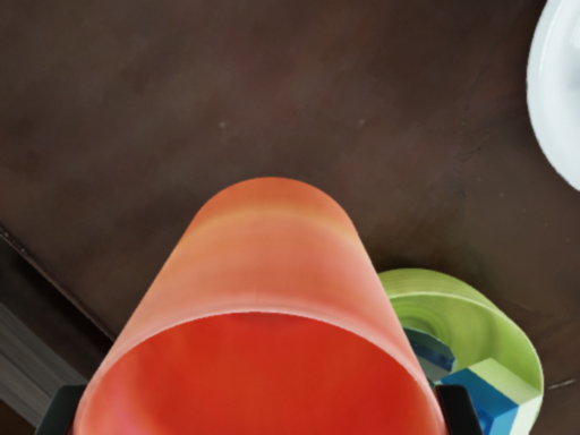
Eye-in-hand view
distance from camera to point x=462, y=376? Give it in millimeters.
about 315mm
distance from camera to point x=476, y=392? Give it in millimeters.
about 305mm
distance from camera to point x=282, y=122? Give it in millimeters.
about 313mm
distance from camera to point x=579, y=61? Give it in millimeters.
about 292mm
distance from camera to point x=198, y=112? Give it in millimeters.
about 312mm
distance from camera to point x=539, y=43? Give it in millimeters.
about 259mm
